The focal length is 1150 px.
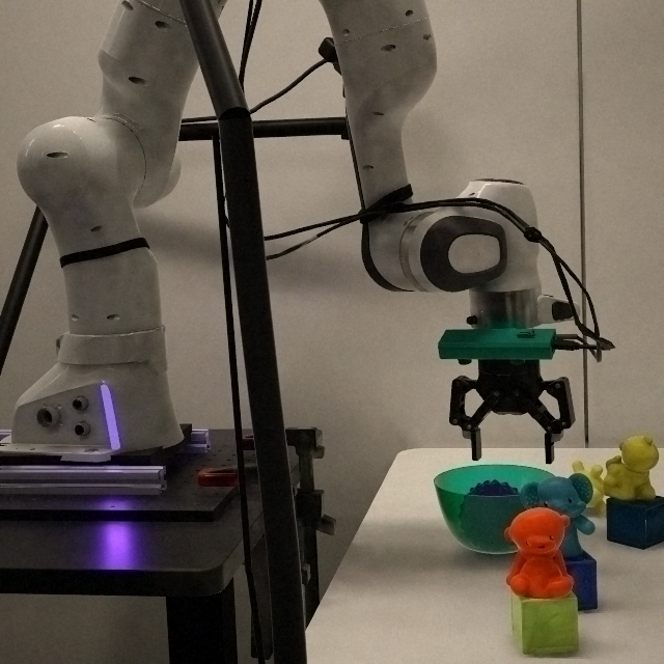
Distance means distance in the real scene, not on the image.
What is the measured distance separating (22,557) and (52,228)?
386 mm

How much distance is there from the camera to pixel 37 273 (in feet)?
6.76

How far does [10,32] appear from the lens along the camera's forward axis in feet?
6.58

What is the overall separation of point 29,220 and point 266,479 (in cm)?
140.3

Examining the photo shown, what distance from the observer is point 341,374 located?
198.1cm

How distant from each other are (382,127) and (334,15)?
5.79 inches

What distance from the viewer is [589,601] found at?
120.2 centimetres

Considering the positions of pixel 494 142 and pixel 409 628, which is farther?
pixel 494 142

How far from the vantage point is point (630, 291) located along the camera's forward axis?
1.87 m

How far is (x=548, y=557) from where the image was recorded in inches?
43.70

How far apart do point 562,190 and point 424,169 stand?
22.9 centimetres

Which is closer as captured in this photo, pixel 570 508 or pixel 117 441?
pixel 570 508

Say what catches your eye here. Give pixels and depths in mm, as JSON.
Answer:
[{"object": "yellow animal toy", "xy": [638, 460], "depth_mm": 1376}, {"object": "orange toy", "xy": [544, 579], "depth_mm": 1096}, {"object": "light green block", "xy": [552, 615], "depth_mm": 1094}]

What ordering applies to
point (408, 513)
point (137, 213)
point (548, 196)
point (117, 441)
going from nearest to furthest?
point (117, 441) < point (408, 513) < point (548, 196) < point (137, 213)

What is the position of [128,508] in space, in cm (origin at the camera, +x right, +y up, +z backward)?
(-21.8, -18.9, -122.3)

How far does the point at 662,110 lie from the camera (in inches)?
71.84

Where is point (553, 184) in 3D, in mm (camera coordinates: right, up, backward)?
(362, 242, -1872)

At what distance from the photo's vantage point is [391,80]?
4.078ft
